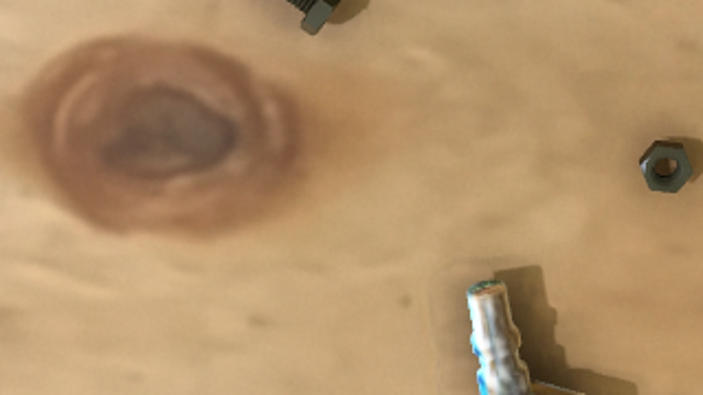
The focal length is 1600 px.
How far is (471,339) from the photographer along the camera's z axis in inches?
13.52

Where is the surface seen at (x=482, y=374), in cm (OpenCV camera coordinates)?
(2.8, 3.8, 34.5)

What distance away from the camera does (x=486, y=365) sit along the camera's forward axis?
13.49 inches

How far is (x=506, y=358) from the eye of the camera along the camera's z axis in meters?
0.341

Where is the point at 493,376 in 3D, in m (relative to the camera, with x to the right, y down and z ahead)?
(0.030, 0.039, 0.342)

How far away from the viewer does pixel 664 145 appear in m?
0.330

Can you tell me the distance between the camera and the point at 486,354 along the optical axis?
0.340 metres

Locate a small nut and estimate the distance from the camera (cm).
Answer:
(657,154), 33.0 cm

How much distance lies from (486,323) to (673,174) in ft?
0.166

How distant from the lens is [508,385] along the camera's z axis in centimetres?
34.1

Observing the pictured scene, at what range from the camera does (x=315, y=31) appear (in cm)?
32.3

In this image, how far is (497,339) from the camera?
339 mm
